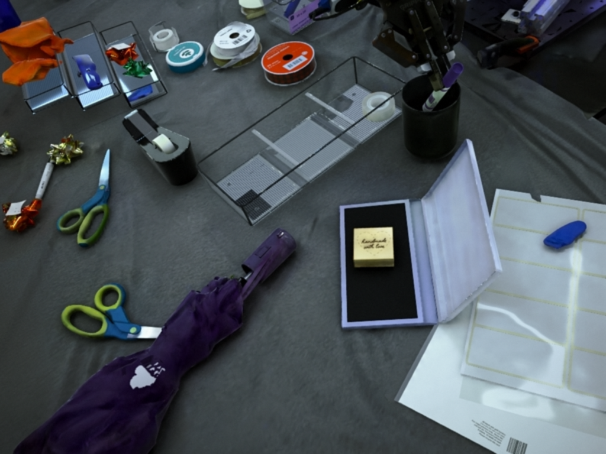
Q: Which one's further back, point (x=114, y=217) or the orange-red ribbon spool at (x=296, y=54)?
A: orange-red ribbon spool at (x=296, y=54)
Q: The purple umbrella at (x=125, y=385) vs the orange cloth at (x=31, y=51), which is nearer the lens?
A: purple umbrella
Q: Compare the depth of point (x=145, y=5) and the clear tray at (x=263, y=164). Which is farther?
A: point (x=145, y=5)
Q: Estimate the camera's range to point (x=129, y=300). Give it in m. Number only.
A: 0.752
Q: I'm trying to tell which is farther from the camera, point (x=339, y=166) or point (x=216, y=347).
A: point (x=339, y=166)
Q: How far into the scene is point (x=255, y=380), counting from the camera, in m? Number only.
A: 0.646
Q: How far into the scene is point (x=564, y=62), counting from the camera, in m? Number only.
A: 0.881
